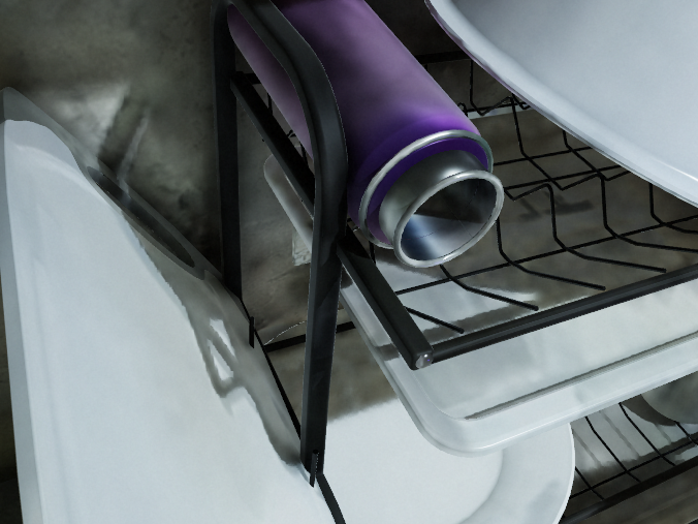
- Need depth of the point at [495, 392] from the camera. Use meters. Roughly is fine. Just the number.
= 0.36
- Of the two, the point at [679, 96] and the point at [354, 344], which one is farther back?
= point at [354, 344]
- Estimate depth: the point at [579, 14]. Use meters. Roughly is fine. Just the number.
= 0.30
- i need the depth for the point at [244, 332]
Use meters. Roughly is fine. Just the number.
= 0.51
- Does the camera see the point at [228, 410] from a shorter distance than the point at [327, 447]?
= yes
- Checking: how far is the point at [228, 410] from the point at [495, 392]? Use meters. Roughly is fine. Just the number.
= 0.14
